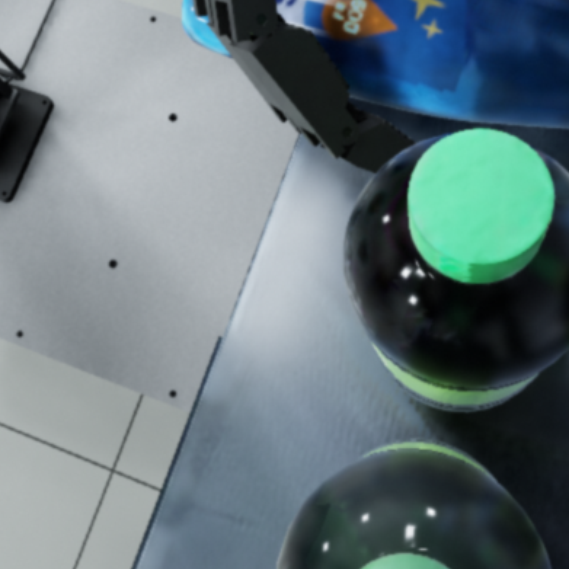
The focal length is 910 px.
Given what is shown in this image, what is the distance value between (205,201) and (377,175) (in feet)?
3.44

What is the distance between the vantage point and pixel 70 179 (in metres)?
1.31

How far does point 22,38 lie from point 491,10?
3.799 ft

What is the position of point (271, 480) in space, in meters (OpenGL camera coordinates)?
(-0.005, -0.079, -0.376)

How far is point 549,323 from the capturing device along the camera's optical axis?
0.23m

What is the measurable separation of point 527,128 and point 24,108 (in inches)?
42.49

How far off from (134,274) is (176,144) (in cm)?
19.7

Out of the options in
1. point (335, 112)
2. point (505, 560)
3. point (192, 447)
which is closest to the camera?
point (505, 560)

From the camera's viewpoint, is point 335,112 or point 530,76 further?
point 530,76

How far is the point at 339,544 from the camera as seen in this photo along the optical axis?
0.22m

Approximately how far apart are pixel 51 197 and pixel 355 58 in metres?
1.02

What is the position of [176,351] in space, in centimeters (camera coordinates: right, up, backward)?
(-14.8, -9.0, -125.1)

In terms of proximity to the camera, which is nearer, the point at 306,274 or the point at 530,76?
the point at 530,76

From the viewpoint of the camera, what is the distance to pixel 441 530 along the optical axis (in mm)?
212

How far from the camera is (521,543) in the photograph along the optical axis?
219 mm

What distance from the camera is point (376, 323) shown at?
24.0cm

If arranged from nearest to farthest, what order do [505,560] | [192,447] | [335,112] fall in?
[505,560] < [335,112] < [192,447]

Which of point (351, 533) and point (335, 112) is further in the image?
point (335, 112)

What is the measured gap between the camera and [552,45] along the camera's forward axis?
34.7cm

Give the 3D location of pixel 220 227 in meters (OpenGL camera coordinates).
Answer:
(-0.090, 0.081, -1.272)

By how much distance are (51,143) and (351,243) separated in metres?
1.16

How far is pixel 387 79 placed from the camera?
14.15 inches

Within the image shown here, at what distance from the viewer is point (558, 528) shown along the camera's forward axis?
35.8 centimetres
